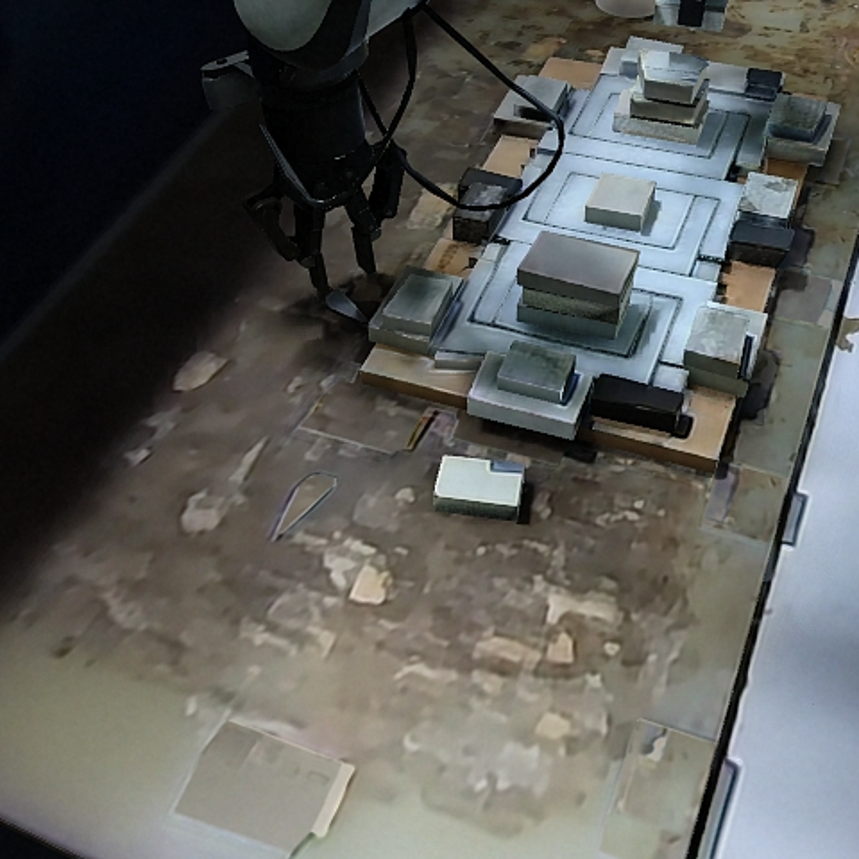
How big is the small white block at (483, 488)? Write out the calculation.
Actual size ≈ 6.2 cm
Edges: (436, 482), (522, 493)
Size in the image = √((522 − 436)² + (493 − 482)²) = 87 px
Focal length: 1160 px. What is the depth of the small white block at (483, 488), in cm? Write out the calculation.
Depth = focal length × actual size ÷ size in the image = 1160 × 6.2 ÷ 87 = 82.7 cm
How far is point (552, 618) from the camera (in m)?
0.78
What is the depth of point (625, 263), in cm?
90.3
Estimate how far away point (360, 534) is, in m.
0.84
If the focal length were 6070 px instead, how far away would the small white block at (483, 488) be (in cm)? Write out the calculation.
Depth = focal length × actual size ÷ size in the image = 6070 × 6.2 ÷ 87 = 432.6 cm
